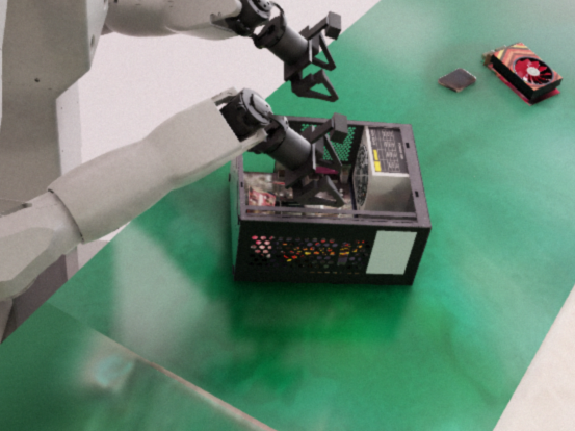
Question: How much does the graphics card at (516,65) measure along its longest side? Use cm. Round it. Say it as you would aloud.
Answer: Nineteen centimetres

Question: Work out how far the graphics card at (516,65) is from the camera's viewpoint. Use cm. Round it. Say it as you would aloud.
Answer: Two hundred thirty-seven centimetres

